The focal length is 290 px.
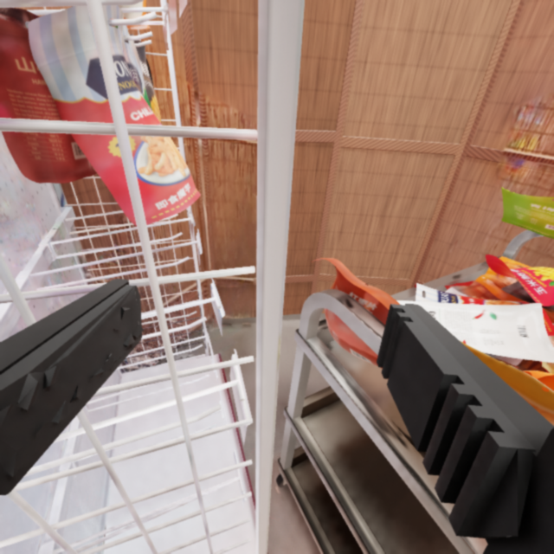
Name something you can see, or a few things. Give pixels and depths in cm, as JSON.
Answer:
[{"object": "white wire rack", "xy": [196, 487], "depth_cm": 23.4}, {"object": "red snack packet", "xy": [533, 280], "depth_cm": 61.5}, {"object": "green plum packet", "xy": [542, 222], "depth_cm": 53.7}]

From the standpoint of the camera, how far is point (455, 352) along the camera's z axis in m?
0.049

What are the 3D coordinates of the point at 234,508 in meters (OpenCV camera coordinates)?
(-0.109, 0.591, 0.734)

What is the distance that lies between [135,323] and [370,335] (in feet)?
1.147

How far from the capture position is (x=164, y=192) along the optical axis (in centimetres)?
40.0

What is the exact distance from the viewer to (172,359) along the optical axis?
0.154 metres

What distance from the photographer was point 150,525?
2.279ft

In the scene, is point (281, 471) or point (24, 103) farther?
point (281, 471)

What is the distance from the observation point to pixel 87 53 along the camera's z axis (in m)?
0.319

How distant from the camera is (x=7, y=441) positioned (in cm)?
3.6

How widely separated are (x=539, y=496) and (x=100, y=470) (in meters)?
0.986

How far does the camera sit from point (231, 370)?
1.100 ft

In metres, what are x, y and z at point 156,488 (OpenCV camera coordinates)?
(-0.318, 0.558, 0.758)

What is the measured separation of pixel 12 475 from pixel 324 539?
3.040 ft

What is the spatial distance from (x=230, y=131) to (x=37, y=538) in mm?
679

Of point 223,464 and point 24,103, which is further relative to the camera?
point 223,464

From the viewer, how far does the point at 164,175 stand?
0.392 meters

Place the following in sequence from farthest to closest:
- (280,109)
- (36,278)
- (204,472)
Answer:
(204,472) > (36,278) > (280,109)
